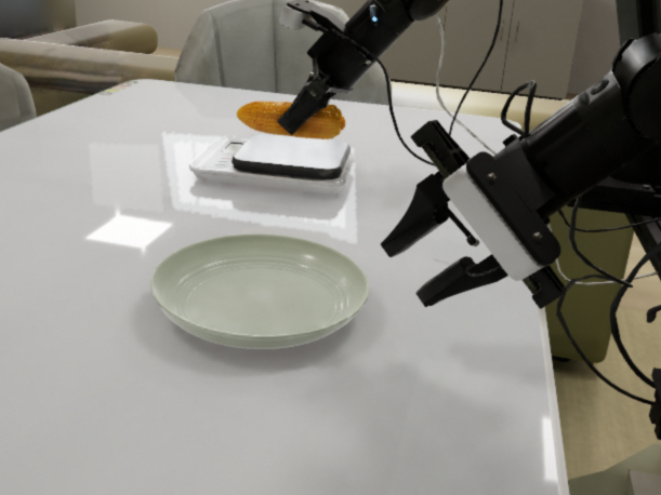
The distance from the camera to the spot at pixel (x=622, y=173) is 102.3 cm.
In this image, the depth of the green plate at pixel (x=210, y=278) is roughly 68.7 cm.
Between the spot at pixel (x=509, y=197) and the spot at pixel (x=650, y=176), the greater distance from the camera belongs to the spot at pixel (x=650, y=176).
Relative to the camera, the spot at pixel (x=111, y=63) sits at a depth of 193.4 cm.
The distance between the lens and the spot at pixel (x=554, y=307) is 186.3 cm.
The z-distance from the camera to the spot at pixel (x=585, y=446) is 167.6 cm.
The distance from the camera to the spot at pixel (x=633, y=470) is 108.6 cm.
